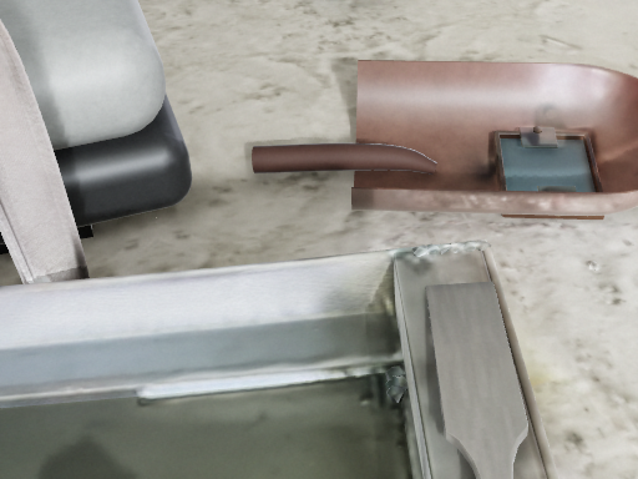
1. Is it the spot at pixel (x=238, y=197) or the wooden handled steel chisel located at (x=500, y=425) that's closer to the camera?
Should be the wooden handled steel chisel located at (x=500, y=425).
2. Is it the spot at pixel (x=557, y=275) or the spot at pixel (x=531, y=69) that's closer to the camera?
Should be the spot at pixel (x=557, y=275).
3. Is it the spot at pixel (x=373, y=319) or the spot at pixel (x=211, y=149) that's closer to the camera?
Should be the spot at pixel (x=373, y=319).
4. Estimate depth: the spot at pixel (x=390, y=442). [cm] No need to be exact.
The depth is 47 centimeters.
5. What is the depth value of the spot at pixel (x=8, y=411) in cm? No need to be exact.
Its depth is about 50 centimeters.
6. Find the distance between the wooden handled steel chisel located at (x=500, y=425) and the spot at pixel (x=211, y=149). [cm] No need to be exact.
I get 55 centimeters.
